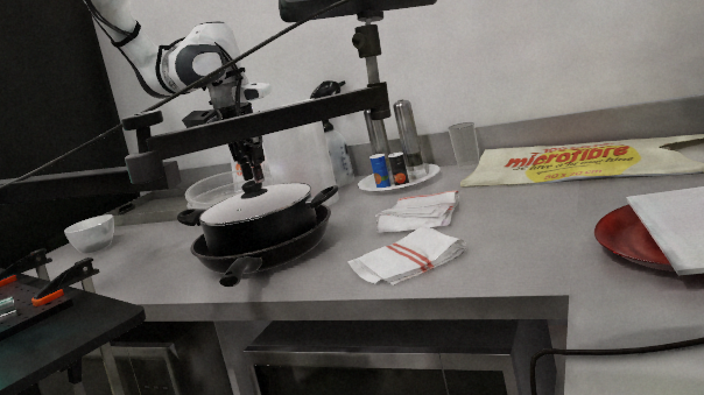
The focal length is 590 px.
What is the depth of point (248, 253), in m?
1.135
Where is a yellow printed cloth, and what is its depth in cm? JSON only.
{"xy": [631, 164], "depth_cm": 126.3}
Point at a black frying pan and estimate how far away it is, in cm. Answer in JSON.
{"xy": [248, 263], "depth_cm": 106.1}
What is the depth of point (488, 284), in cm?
90.8
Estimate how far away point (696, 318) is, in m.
0.703
